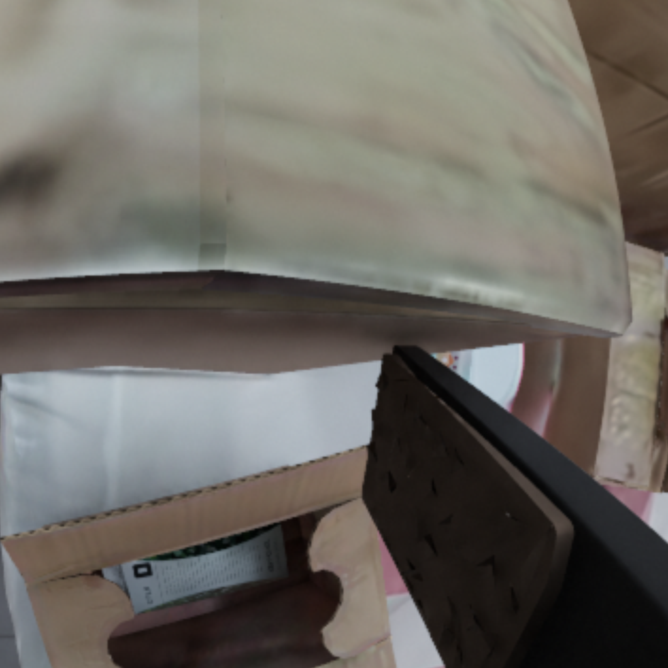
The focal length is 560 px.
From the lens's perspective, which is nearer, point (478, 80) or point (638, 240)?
point (478, 80)

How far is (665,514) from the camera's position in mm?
708

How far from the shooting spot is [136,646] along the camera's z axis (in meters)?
0.360

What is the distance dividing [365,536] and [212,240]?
323mm

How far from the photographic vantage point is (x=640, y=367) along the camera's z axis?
1.487ft

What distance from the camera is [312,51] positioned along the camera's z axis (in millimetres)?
45

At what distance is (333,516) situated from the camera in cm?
31.8

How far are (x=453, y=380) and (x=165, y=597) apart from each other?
1.174 ft

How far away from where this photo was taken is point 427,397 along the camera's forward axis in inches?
2.69

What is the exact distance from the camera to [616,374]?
454 millimetres

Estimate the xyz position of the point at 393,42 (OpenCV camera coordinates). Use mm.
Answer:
(7, -28, 50)

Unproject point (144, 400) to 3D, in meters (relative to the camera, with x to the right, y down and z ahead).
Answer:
(-0.147, 0.052, 0.419)

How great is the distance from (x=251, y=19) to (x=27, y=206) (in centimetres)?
2.4

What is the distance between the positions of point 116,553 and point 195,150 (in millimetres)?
273

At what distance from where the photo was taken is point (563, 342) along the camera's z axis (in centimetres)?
52.4

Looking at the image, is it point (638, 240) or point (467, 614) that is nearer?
point (467, 614)

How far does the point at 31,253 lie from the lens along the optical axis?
1.33 inches

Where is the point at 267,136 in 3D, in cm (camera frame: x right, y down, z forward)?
(-0.5, -1.5, 4.1)

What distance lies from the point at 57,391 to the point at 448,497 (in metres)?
0.399

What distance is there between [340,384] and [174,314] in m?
0.436

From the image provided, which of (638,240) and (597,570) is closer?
(597,570)
